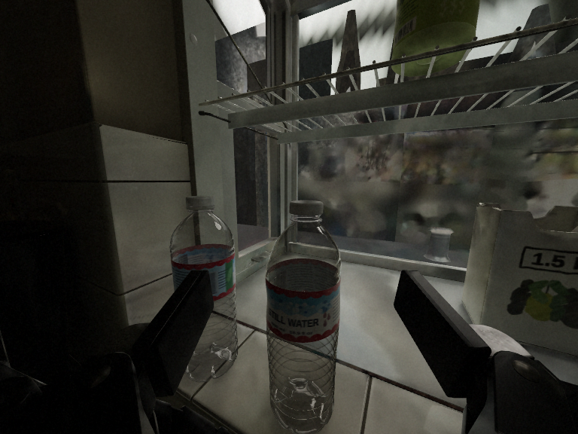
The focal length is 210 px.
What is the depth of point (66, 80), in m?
0.230
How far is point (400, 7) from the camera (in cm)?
19.9
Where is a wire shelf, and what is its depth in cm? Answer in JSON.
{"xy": [515, 77], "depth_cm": 19.8}
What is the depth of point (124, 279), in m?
0.251
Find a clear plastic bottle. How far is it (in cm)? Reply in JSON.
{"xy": [302, 257], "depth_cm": 15.0}
